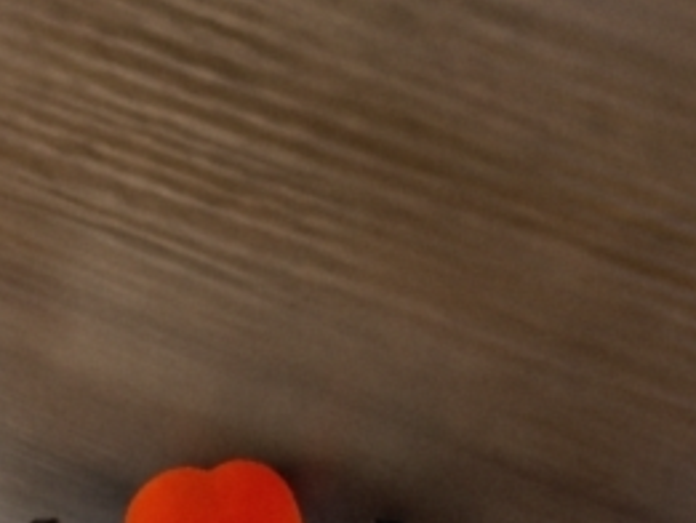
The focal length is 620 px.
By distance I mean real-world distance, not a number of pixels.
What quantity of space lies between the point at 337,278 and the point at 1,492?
134mm

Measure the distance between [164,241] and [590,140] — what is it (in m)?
0.080

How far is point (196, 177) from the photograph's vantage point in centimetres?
11.8

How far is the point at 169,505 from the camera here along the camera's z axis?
133 millimetres

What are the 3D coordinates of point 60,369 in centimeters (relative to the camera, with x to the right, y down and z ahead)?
(-7.5, 2.8, 14.6)

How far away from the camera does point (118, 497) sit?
16.9 centimetres

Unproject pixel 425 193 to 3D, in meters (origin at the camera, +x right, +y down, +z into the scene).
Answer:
(0.012, -0.012, 0.118)

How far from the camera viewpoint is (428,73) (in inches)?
4.24

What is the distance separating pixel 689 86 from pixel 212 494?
12.1 centimetres

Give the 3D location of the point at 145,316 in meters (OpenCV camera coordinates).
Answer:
(-0.048, 0.013, 0.136)

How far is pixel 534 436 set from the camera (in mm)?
146

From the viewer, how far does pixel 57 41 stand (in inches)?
4.16

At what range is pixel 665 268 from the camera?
4.88 inches

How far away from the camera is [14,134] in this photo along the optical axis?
11.5cm

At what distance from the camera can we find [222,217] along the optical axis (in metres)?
0.122

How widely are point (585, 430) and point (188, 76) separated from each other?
0.362 ft

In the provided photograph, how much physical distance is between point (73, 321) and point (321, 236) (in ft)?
0.212

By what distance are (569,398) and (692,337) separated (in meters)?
0.025
